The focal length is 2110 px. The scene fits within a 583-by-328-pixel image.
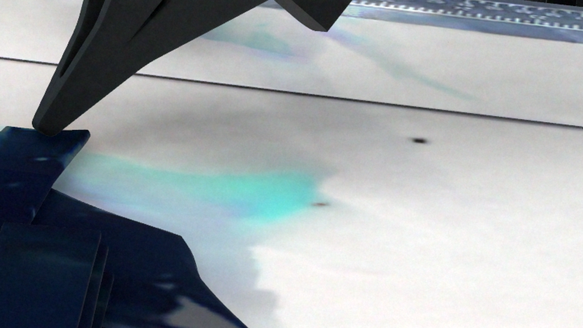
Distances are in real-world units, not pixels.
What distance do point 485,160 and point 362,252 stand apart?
0.078m

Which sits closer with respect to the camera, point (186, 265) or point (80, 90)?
point (186, 265)

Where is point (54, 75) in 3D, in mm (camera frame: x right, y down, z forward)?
(-65, -24, 576)

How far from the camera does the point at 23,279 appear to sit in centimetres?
46.1

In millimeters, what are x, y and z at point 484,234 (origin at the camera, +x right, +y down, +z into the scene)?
(50, 18, 548)

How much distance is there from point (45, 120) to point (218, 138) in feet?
0.187

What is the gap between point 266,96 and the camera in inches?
24.78

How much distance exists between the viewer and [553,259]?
1.761 ft

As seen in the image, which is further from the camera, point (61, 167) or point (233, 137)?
point (233, 137)

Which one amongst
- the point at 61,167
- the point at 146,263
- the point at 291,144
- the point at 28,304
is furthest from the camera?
the point at 291,144

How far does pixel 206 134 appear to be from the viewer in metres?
0.597

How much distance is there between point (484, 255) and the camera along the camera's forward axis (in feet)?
1.757

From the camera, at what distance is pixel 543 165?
596 mm

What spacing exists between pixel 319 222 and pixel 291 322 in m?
0.060

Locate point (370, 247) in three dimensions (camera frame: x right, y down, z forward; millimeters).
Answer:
(20, 21, 534)

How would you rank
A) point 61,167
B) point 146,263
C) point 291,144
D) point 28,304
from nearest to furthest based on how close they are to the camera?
point 28,304 → point 146,263 → point 61,167 → point 291,144

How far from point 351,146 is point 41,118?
0.301ft

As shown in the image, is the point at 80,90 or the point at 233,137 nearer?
the point at 80,90

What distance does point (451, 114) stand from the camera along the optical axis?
0.629 metres

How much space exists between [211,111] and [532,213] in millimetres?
105

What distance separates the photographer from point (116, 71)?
1.820ft

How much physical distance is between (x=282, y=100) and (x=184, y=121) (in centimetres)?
3.6

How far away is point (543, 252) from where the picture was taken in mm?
540
